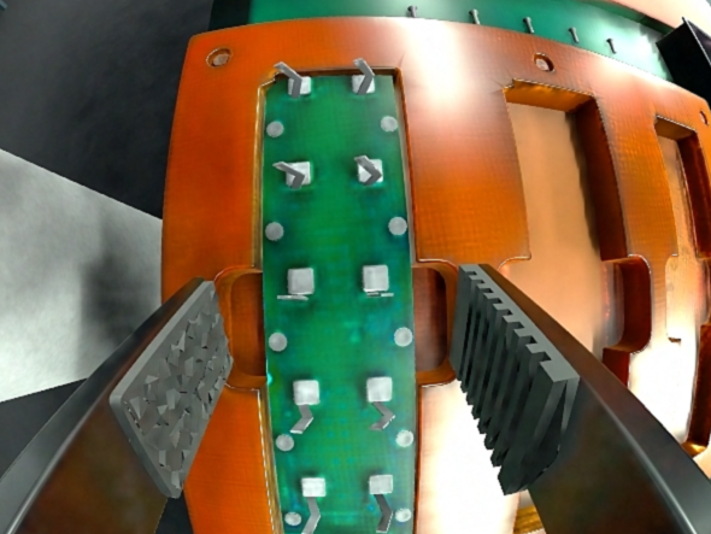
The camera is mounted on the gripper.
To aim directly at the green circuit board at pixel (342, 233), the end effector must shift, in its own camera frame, up.
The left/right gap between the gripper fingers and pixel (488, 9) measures 8 cm to the right.
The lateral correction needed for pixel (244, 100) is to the left.
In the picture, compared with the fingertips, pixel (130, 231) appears higher.
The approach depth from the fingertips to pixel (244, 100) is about 5 cm.
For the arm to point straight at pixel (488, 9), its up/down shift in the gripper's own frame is 12 cm up.
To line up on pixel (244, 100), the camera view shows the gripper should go up.
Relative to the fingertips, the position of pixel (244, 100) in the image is higher.
